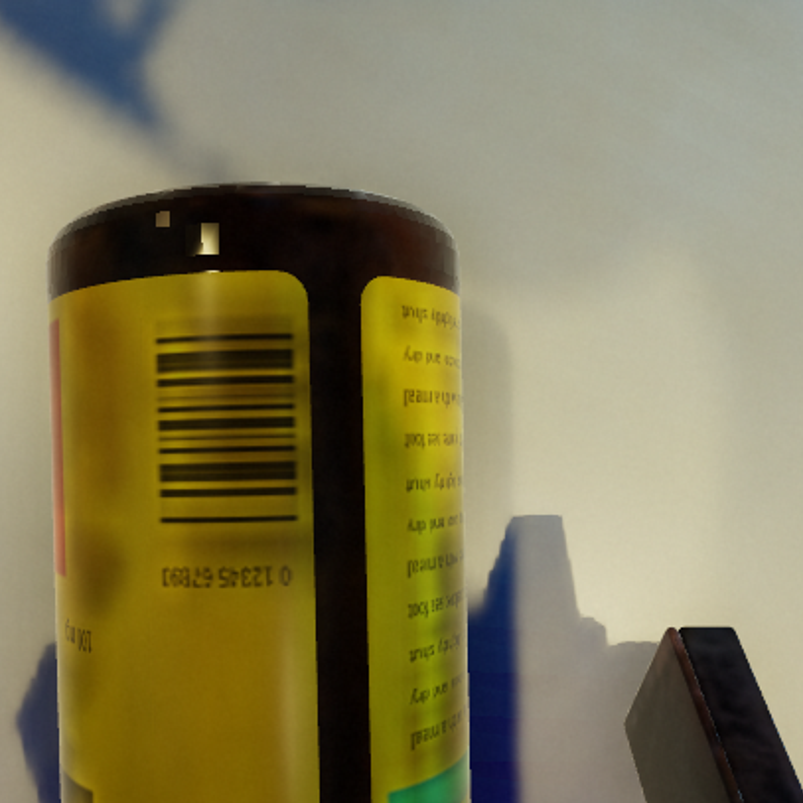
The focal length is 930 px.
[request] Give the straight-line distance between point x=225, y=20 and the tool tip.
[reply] About 84 mm straight-line.
